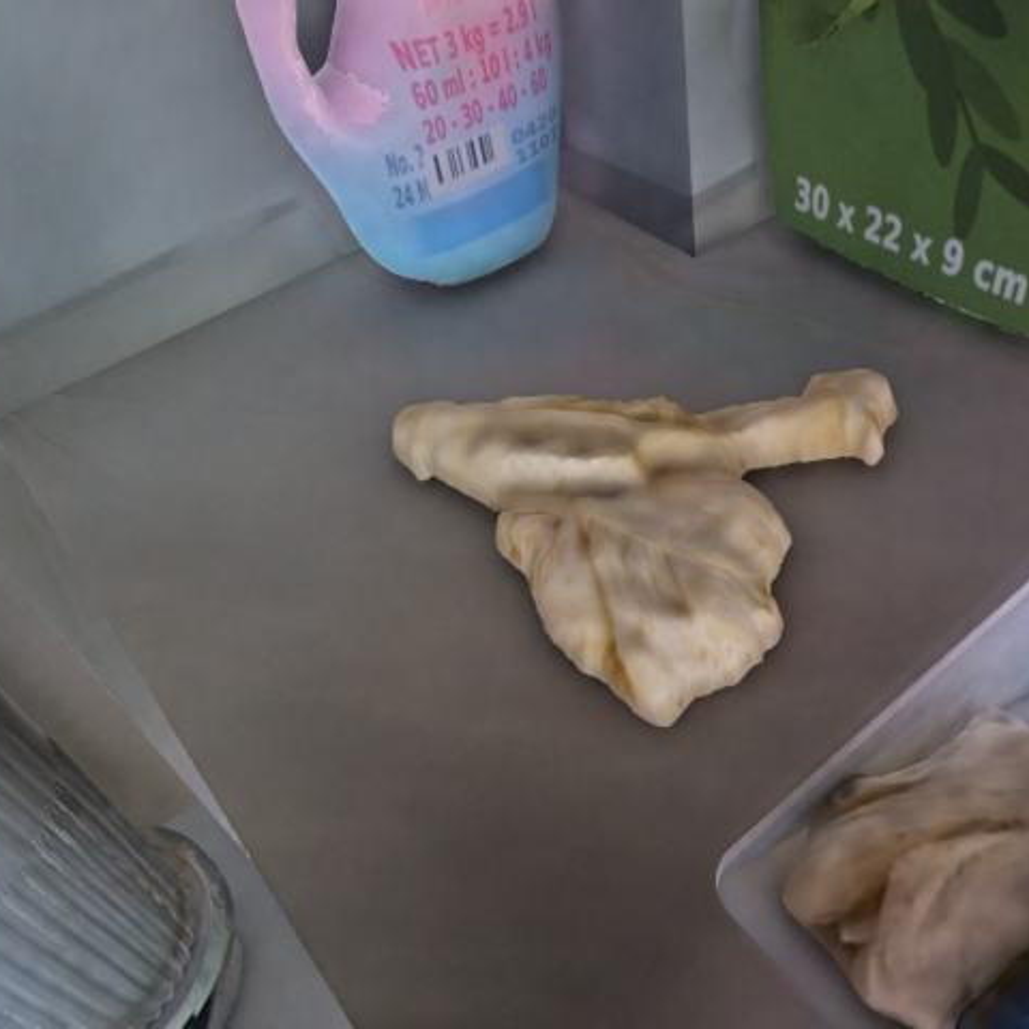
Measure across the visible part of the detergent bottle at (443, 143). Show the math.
Actual span ~ 17.4 cm
Edges: (291, 143), (559, 143)
Span in the image = 559 - 291 = 268 px
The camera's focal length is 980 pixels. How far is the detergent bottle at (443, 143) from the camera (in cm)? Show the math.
Depth = focal length * actual span / span in the image = 980 * 17.4 / 268 = 63.6 cm
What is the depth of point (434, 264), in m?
0.648
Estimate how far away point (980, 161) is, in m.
0.530
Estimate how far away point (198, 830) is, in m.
1.355
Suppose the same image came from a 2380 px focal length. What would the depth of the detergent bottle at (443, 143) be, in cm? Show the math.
Depth = focal length * actual span / span in the image = 2380 * 17.4 / 268 = 154.5 cm
